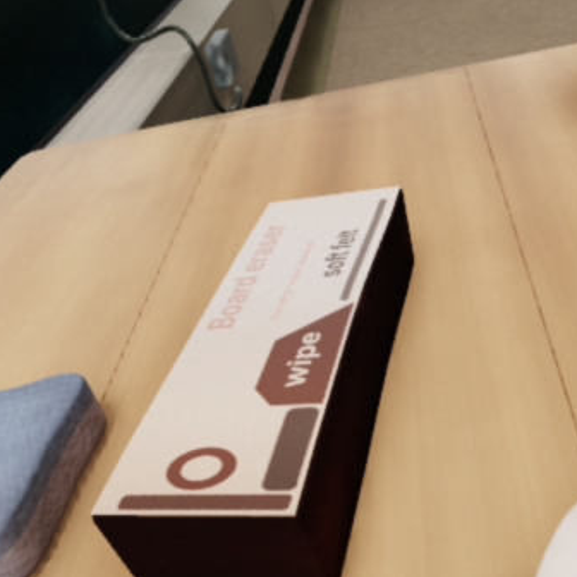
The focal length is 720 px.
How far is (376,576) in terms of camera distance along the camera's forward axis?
16.2cm

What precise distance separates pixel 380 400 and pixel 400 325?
4.0 centimetres

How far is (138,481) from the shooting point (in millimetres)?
165

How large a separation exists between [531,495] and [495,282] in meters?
0.102

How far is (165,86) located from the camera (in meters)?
0.860

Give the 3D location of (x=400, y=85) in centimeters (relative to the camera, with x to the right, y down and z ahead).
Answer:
(7.1, -12.3, 46.8)

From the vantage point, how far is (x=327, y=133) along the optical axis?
0.428 meters

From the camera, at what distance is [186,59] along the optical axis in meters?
0.950

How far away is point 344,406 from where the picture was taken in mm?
182

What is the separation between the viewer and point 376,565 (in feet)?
0.540

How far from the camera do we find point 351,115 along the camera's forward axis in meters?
0.443

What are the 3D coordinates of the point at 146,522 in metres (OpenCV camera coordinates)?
(-0.031, 0.052, 0.156)

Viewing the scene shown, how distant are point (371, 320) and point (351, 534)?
0.068 m

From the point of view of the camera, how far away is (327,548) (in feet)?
0.514

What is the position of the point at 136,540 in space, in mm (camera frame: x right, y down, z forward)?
(-35, 58, 161)
